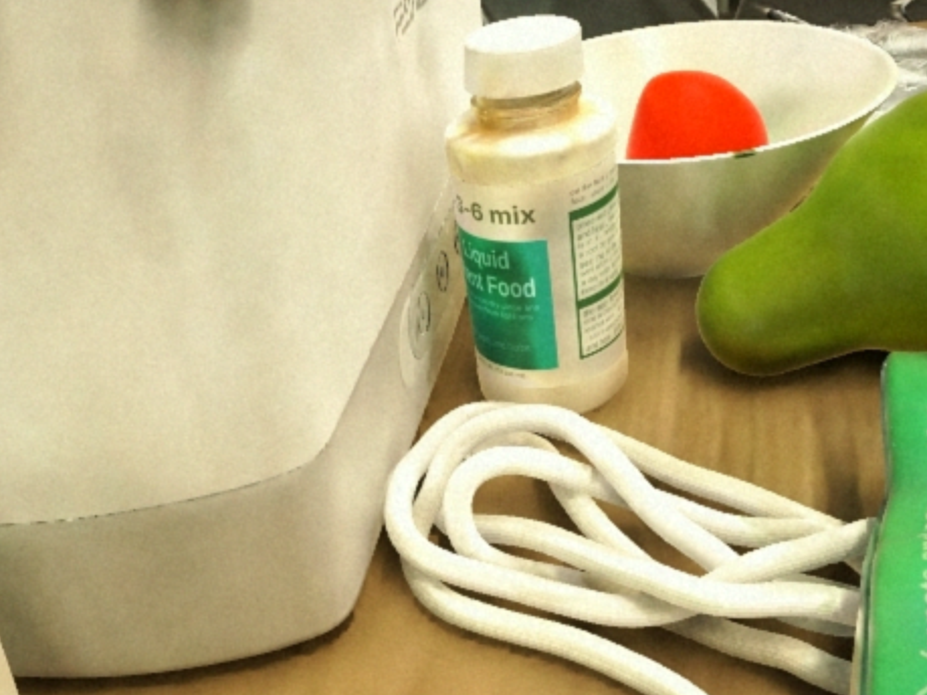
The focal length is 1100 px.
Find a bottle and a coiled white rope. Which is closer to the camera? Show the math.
Bottle: pixel (548, 338), depth ≈ 27.3 cm
Coiled white rope: pixel (831, 607), depth ≈ 19.3 cm
Comparison: 19.3 < 27.3
Closer to the camera: coiled white rope
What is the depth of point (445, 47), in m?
0.31
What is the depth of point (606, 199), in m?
0.26
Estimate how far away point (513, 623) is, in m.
0.22
